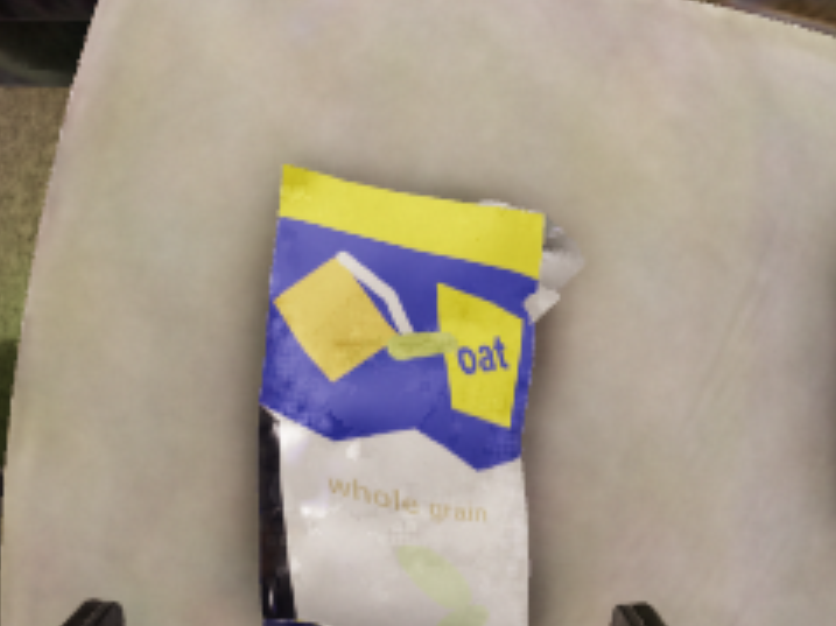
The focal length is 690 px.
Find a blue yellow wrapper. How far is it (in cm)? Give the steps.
Location: (438, 407)
Edges: (259, 419), (520, 443)
Size in the image = sqrt((520 - 259)^2 + (443 - 419)^2) = 262 px
Physical size: about 5.6 cm
Depth = focal length * physical size / size in the image = 690 * 5.6 / 262 = 14.7 cm
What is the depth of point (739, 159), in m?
0.165
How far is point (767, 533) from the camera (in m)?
0.149
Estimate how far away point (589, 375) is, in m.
0.156
